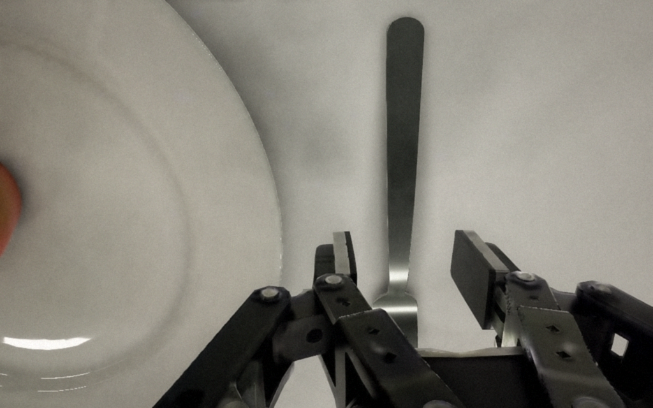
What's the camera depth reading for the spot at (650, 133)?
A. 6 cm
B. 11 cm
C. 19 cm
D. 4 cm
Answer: C
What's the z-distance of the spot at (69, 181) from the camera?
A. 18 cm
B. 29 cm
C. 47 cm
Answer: A
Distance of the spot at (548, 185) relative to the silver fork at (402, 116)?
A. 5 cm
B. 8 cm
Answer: B
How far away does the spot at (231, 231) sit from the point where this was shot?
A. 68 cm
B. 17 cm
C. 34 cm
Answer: B
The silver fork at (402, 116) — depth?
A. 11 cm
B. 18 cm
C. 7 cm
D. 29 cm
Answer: B
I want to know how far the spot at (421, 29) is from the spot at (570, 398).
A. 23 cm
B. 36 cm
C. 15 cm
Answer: C
